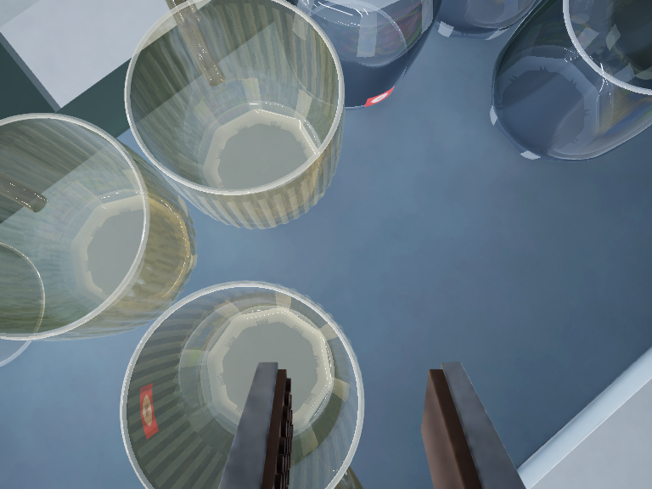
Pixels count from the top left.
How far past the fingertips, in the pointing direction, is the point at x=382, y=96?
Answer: 0.198 m.
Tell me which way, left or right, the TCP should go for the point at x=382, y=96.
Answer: Right.
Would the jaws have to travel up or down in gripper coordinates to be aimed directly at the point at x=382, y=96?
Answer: Up.
